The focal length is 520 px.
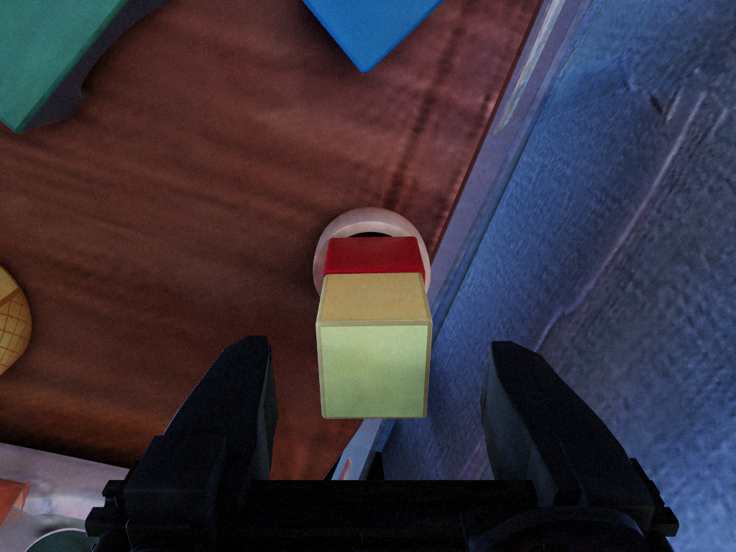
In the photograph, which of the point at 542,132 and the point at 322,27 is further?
the point at 542,132

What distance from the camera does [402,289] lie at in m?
0.14

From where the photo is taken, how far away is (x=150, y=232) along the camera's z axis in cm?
19.6

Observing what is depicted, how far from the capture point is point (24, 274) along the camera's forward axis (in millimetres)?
203

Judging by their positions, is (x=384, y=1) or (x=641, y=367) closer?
(x=384, y=1)

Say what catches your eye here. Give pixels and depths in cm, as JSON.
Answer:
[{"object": "cube", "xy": [364, 315], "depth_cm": 13.0}]

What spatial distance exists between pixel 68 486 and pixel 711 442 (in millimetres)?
287

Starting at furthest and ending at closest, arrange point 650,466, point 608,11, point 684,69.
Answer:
point 608,11 > point 684,69 > point 650,466

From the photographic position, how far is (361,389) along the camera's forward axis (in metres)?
0.14

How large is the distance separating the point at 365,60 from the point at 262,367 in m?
0.09

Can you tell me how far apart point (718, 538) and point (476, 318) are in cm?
24.4

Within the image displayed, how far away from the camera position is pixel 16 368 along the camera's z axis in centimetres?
22.2

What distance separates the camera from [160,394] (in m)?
0.23

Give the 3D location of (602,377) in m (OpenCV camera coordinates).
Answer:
(0.136, 0.059, 0.301)

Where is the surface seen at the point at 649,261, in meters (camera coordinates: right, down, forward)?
(0.158, -0.008, 0.291)

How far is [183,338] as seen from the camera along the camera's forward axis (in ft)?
0.71

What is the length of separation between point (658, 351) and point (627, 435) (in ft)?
0.16

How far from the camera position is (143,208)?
19.2 cm
